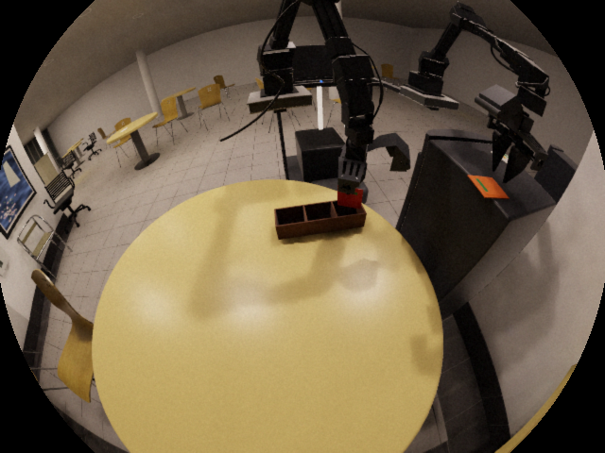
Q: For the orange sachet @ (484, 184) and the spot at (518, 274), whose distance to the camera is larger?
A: The spot at (518, 274)
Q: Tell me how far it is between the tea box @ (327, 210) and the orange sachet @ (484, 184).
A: 41.5 cm
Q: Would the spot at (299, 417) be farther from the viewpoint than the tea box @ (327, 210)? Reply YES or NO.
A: NO
